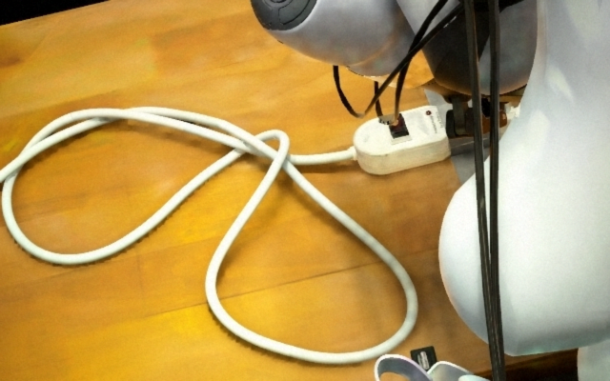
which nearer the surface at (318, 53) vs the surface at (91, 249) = The surface at (318, 53).
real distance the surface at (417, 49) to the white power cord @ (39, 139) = 0.6 m.
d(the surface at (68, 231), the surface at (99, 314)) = 0.1 m.
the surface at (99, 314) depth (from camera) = 1.5 m.
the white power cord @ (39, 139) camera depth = 1.6 m.
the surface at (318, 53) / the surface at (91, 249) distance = 0.4 m.
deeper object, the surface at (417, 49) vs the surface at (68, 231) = The surface at (68, 231).
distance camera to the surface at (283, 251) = 1.5 m.
